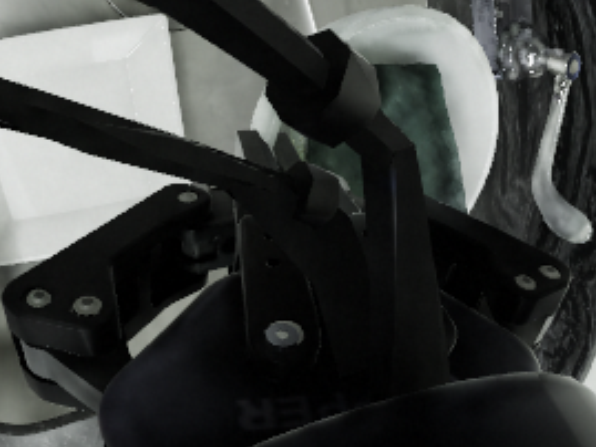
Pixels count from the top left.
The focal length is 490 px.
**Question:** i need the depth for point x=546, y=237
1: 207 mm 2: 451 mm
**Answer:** 2

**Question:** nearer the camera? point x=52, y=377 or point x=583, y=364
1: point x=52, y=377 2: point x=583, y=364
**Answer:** 1

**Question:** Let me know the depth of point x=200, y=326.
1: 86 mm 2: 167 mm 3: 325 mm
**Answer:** 1

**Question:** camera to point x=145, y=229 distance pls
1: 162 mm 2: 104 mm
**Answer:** 2

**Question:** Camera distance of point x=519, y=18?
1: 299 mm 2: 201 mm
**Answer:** 1

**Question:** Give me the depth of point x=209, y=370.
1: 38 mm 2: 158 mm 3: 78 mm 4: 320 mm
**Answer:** 3

